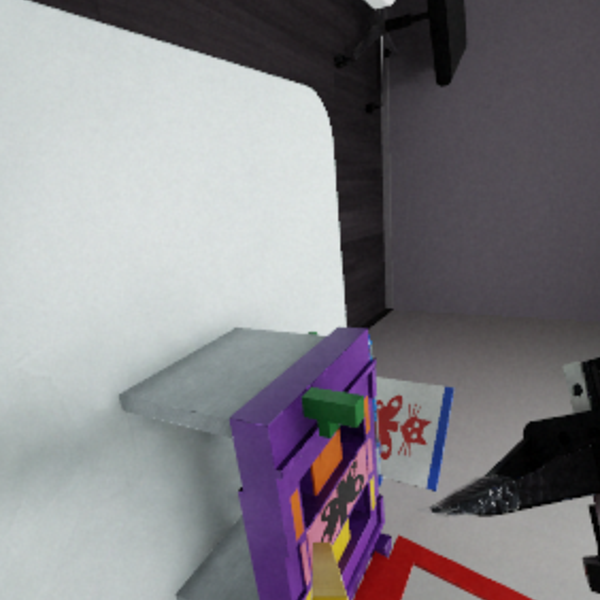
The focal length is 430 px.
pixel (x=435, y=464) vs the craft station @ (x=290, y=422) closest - the craft station @ (x=290, y=422)
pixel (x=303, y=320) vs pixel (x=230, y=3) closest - pixel (x=303, y=320)
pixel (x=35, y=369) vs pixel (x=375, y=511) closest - pixel (x=35, y=369)
